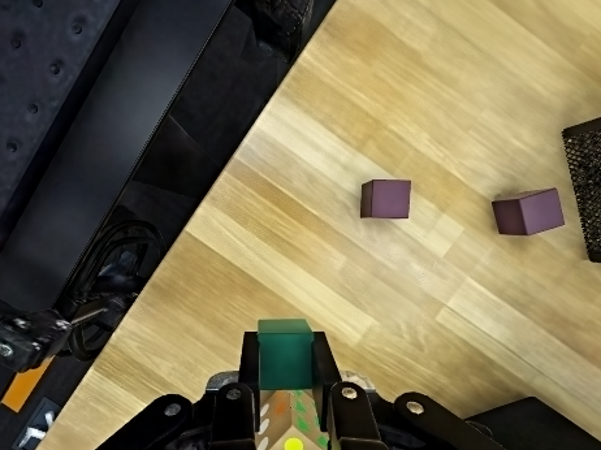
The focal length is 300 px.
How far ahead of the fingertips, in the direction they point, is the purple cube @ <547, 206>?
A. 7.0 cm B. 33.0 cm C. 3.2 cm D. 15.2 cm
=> A
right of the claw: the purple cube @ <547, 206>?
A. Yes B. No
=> A
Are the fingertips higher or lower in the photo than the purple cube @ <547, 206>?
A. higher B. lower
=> B
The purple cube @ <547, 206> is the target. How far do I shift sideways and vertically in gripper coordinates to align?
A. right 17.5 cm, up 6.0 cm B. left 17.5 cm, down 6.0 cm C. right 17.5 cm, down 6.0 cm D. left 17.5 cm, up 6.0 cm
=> A
